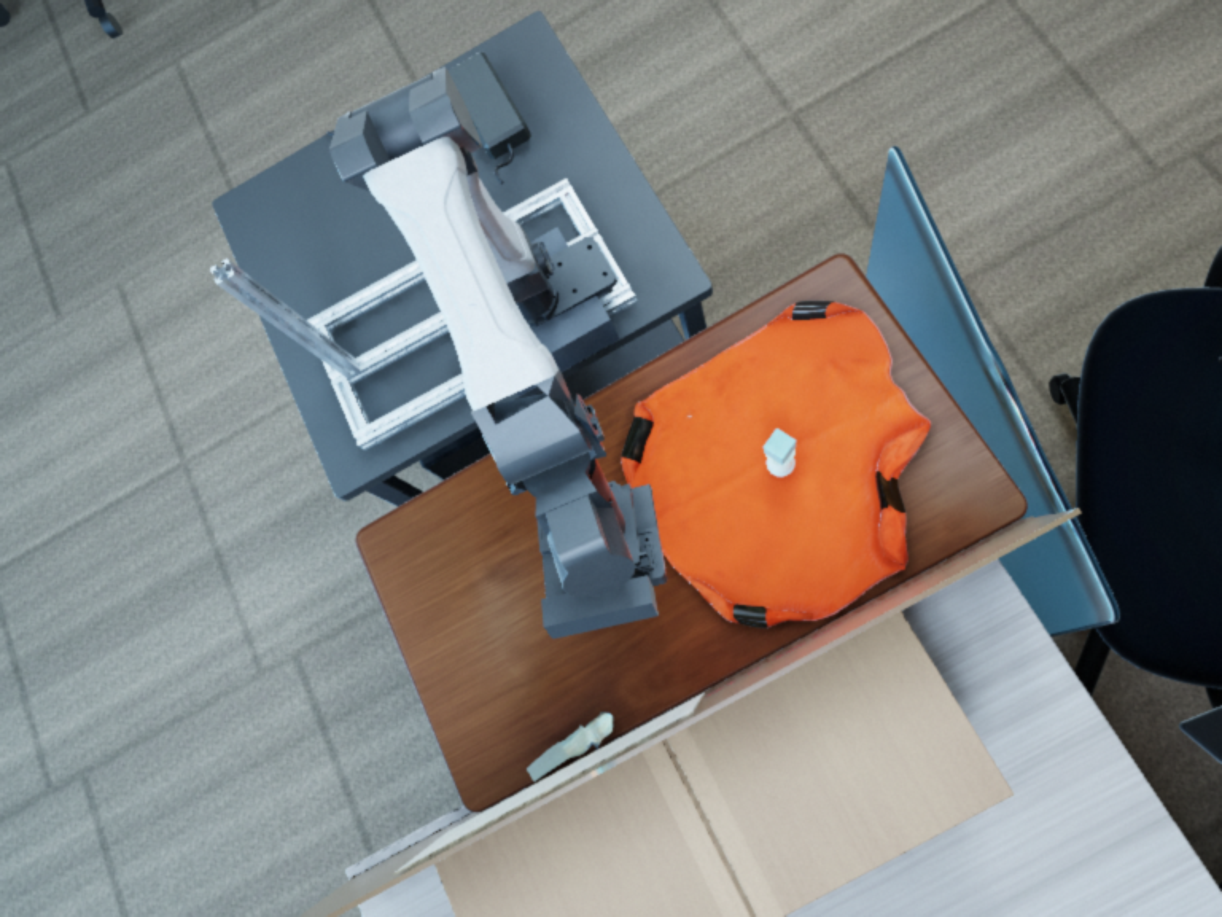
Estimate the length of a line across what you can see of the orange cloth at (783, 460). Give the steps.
Real span ≈ 29.5 cm
Endpoints: (716, 355), (866, 590)
Span in the image = √((866 - 716)² + (590 - 355)²) = 279 px
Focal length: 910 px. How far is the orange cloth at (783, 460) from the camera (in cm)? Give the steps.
Distance from the camera = focal length × real span / span in the image = 910 × 29.5 / 279 = 96.2 cm
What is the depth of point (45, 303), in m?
2.15
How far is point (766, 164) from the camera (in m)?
1.89
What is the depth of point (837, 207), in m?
1.83
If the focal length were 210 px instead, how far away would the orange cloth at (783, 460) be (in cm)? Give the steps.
Distance from the camera = focal length × real span / span in the image = 210 × 29.5 / 279 = 22.2 cm
